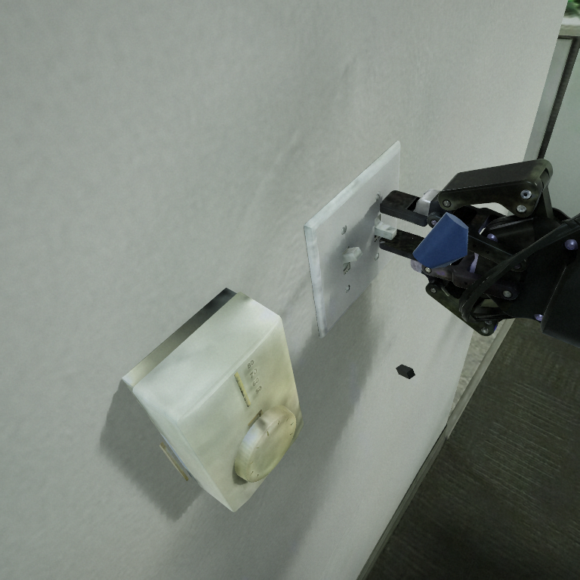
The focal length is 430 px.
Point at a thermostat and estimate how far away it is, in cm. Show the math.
Pixel: (248, 340)
Edge pixels: (172, 450), (288, 349)
Size in pixels = √((288 − 172)² + (450 − 349)²) = 154 px
Real size ≈ 7.9 cm
Distance from the camera = focal length × real size / size in pixels = 430 × 7.9 / 154 = 22.1 cm
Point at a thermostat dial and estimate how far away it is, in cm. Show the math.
Pixel: (249, 459)
Edge pixels: (242, 477), (288, 409)
Size in pixels = √((288 − 242)² + (477 − 409)²) = 82 px
Real size ≈ 4.2 cm
Distance from the camera = focal length × real size / size in pixels = 430 × 4.2 / 82 = 22.0 cm
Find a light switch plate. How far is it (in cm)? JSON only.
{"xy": [355, 218], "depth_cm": 31.0}
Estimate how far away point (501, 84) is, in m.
0.472
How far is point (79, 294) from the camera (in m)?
0.165
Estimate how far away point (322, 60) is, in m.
0.224
